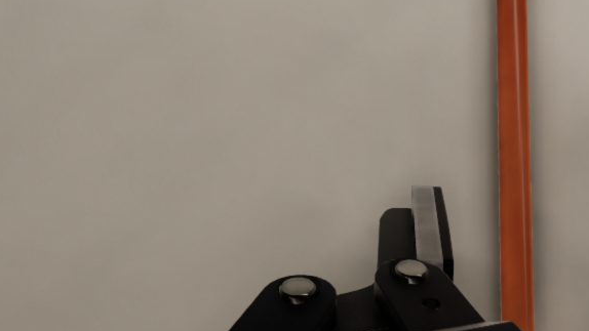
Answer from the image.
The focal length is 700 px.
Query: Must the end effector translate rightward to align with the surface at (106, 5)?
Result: No
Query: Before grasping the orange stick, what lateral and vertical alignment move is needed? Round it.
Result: Left: 0 inches and up: 1 inch
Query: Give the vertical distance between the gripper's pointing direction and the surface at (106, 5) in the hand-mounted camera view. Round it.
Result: Up: 2 inches
